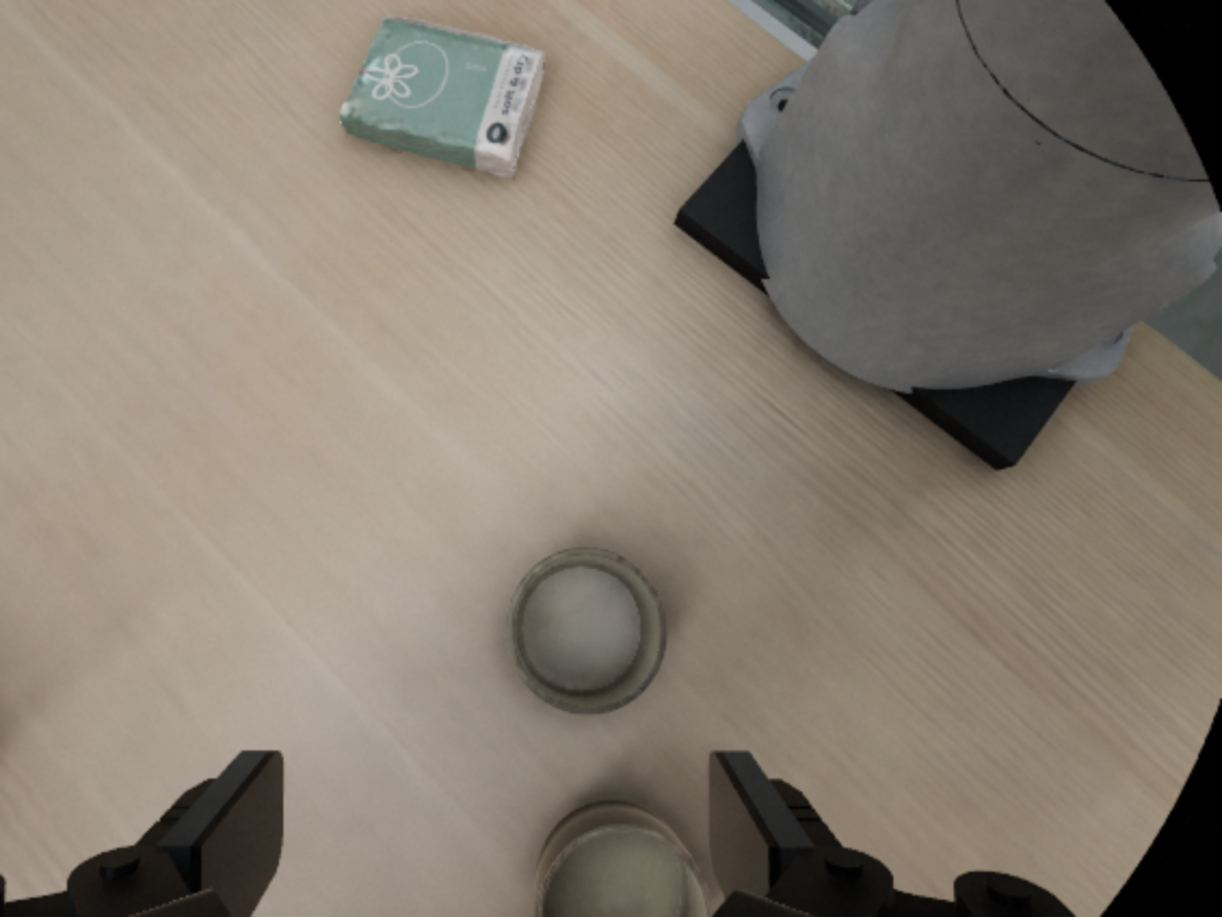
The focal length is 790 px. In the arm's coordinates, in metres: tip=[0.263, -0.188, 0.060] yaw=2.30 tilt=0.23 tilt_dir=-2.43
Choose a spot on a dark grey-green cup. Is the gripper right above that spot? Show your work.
Dark grey-green cup: at (561, 636)
Where the gripper would land: (511, 703)
Gap right in the image ≈ 0.020 m
Gap up in the image ≈ 0.025 m
Image right, in the arm's axes = (cos(yaw), sin(yaw)) = (cos(2.30), sin(2.30)) = (-0.666, 0.746)
Image up, in the arm's axes = (-sin(yaw), cos(yaw)) = (-0.746, -0.666)
Move = gap right × image right + gap up × image up = 0.020 × (-0.666, 0.746) + 0.025 × (-0.746, -0.666) = (-0.032, -0.002) m
New position = tip + move = (0.263, -0.188) + (-0.032, -0.002) = (0.231, -0.190) m
Distance to move = √((-0.032)² + (-0.002)²) = 0.032 m
Lined up (within 0.02 m)? 0.032 ≥ 0.02, so no
